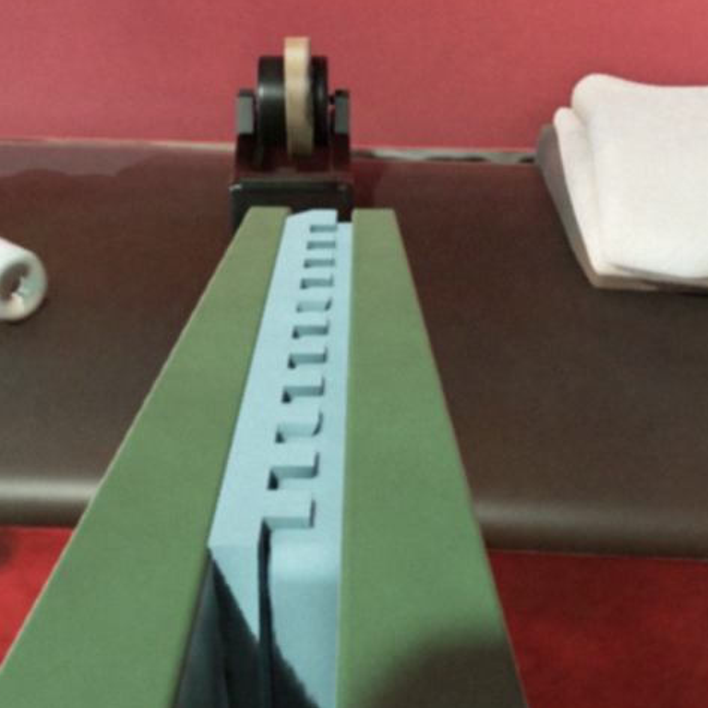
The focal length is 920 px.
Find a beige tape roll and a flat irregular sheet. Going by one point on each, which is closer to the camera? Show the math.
Beige tape roll: at (303, 69), depth ≈ 68.9 cm
Flat irregular sheet: at (14, 159), depth ≈ 82.3 cm
Comparison: 68.9 < 82.3
Closer to the camera: beige tape roll
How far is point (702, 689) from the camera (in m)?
0.602
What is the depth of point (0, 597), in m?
0.587
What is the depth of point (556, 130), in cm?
84.3
